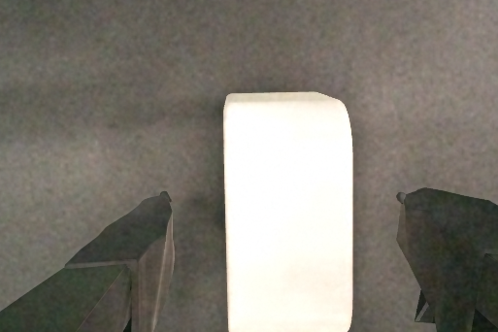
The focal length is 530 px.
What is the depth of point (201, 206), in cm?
13.0
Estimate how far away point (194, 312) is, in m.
0.133
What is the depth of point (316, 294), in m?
0.086
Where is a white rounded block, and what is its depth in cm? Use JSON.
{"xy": [298, 193], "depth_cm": 8.4}
